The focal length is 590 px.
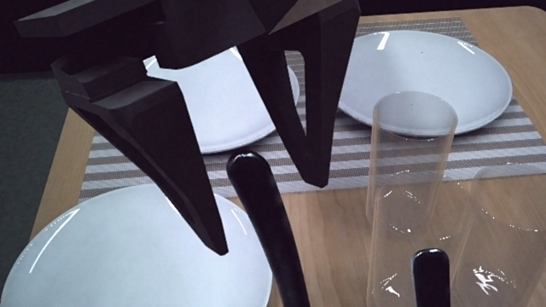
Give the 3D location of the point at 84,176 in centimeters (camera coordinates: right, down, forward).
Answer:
(-17.9, 2.2, 55.7)

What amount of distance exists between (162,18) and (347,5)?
0.210 feet

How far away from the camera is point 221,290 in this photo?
44.7 centimetres

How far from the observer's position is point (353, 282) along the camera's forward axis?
457 mm

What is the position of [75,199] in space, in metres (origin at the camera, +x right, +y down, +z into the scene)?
(-0.179, 0.042, 0.534)

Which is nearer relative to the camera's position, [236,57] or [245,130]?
[245,130]

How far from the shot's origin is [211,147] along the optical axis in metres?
0.562

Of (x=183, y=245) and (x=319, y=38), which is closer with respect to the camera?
(x=319, y=38)

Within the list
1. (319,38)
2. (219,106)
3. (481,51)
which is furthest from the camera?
(481,51)

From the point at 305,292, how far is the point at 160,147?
9.9cm

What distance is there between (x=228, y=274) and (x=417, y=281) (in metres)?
0.237

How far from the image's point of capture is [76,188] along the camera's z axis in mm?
545

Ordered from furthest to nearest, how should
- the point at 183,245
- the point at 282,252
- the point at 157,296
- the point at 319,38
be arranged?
the point at 183,245, the point at 157,296, the point at 282,252, the point at 319,38

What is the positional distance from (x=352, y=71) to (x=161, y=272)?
0.330 meters

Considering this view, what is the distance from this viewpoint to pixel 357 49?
0.693 meters

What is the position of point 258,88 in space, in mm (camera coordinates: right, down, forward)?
(-6, -28, 250)

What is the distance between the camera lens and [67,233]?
48.8 cm

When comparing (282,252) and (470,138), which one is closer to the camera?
(282,252)

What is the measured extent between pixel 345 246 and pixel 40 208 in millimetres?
273

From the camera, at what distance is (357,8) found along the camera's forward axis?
0.202 meters

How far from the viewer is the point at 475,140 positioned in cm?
58.0

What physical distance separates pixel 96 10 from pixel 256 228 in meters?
0.108

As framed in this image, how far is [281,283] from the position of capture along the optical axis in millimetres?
236
